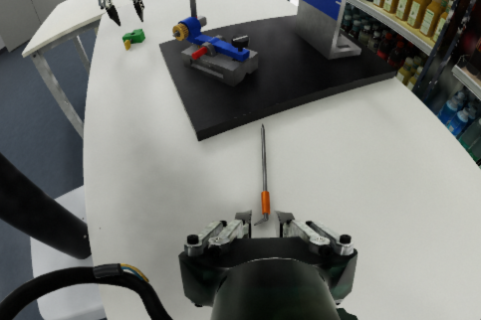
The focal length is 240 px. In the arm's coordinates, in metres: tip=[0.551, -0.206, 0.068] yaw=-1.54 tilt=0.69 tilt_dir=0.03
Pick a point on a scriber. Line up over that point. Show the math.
Scriber: at (265, 201)
Spot straight below the gripper: (261, 222)
Offset right in the image ≈ 0.004 m
Offset up in the image ≈ 0.023 m
Image right, in the arm's axes = (cos(yaw), sin(yaw)) = (cos(-1.54), sin(-1.54)) = (0.031, -1.000)
Image up, in the arm's axes = (-sin(yaw), cos(yaw)) = (1.000, 0.031)
Move = offset right * image right + offset up * image up = 0.004 * (0.031, -1.000) + 0.023 * (1.000, 0.031) = (0.023, -0.003) m
Target = tip + move = (0.551, -0.206) + (0.023, -0.003) = (0.574, -0.209) m
Length of the move = sqrt(0.023^2 + (-0.003)^2) = 0.023 m
Lined up to begin with (within 0.02 m)? 0.023 >= 0.02, so no
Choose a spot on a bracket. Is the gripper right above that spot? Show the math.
Bracket: at (324, 2)
Spot straight below the gripper: (261, 222)
Offset right in the image ≈ 0.104 m
Offset up in the image ≈ 0.333 m
Image right, in the arm's axes = (cos(yaw), sin(yaw)) = (cos(-1.54), sin(-1.54)) = (0.031, -1.000)
Image up, in the arm's axes = (-sin(yaw), cos(yaw)) = (1.000, 0.031)
Move = offset right * image right + offset up * image up = 0.104 * (0.031, -1.000) + 0.333 * (1.000, 0.031) = (0.336, -0.094) m
Target = tip + move = (0.551, -0.206) + (0.336, -0.094) = (0.887, -0.300) m
Length of the move = sqrt(0.336^2 + (-0.094)^2) = 0.349 m
Lined up (within 0.02 m)? 0.349 >= 0.02, so no
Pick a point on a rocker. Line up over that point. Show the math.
Rocker: at (231, 48)
Spot straight below the gripper: (261, 222)
Offset right in the image ≈ -0.047 m
Offset up in the image ≈ 0.240 m
Image right, in the arm's axes = (cos(yaw), sin(yaw)) = (cos(-1.54), sin(-1.54)) = (0.031, -1.000)
Image up, in the arm's axes = (-sin(yaw), cos(yaw)) = (1.000, 0.031)
Move = offset right * image right + offset up * image up = -0.047 * (0.031, -1.000) + 0.240 * (1.000, 0.031) = (0.239, 0.054) m
Target = tip + move = (0.551, -0.206) + (0.239, 0.054) = (0.790, -0.152) m
Length of the move = sqrt(0.239^2 + 0.054^2) = 0.245 m
Lined up to begin with (within 0.02 m)? 0.245 >= 0.02, so no
